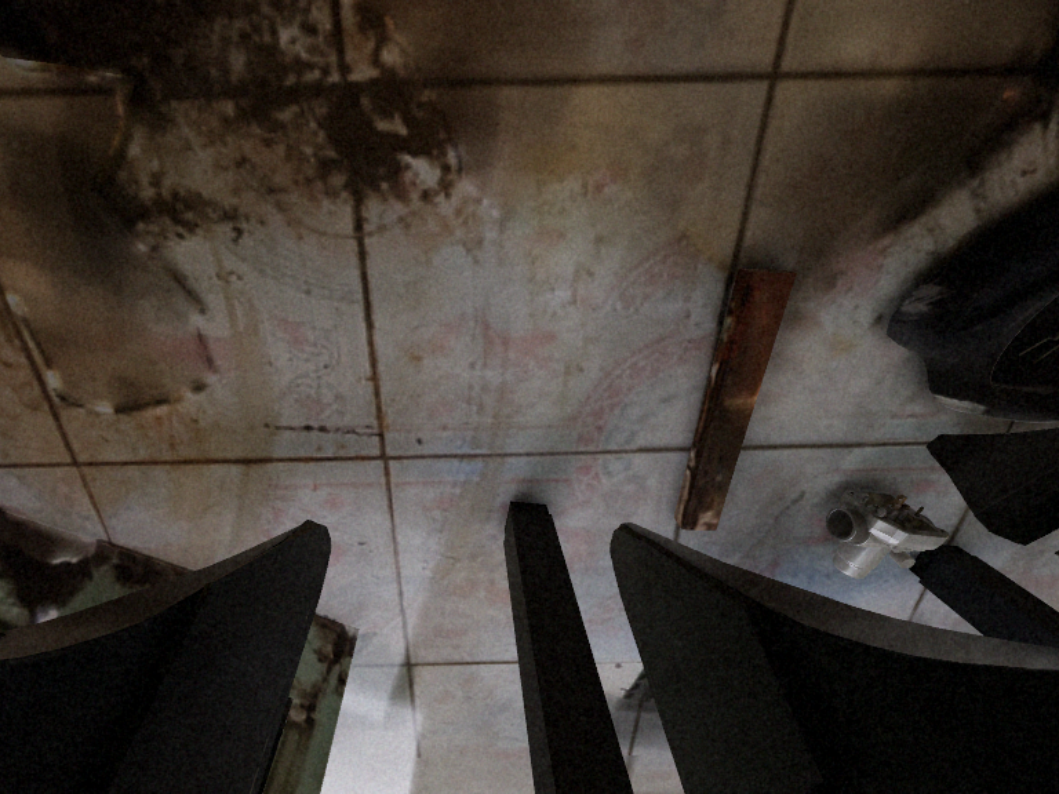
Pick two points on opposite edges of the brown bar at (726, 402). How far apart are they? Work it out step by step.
Real size ≈ 25.1 cm
Opposite edges: (686, 530), (768, 269)
Apparent size = √((768 - 686)² + (530 - 269)²) = 274 px
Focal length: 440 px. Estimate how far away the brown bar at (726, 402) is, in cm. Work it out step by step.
Depth = focal length × real size / apparent size = 440 × 25.1 / 274 = 40.3 cm
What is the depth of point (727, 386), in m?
0.38
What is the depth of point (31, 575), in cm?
40.9
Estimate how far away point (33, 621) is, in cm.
38.1
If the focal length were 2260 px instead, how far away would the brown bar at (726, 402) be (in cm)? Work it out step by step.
Depth = focal length × real size / apparent size = 2260 × 25.1 / 274 = 207.0 cm
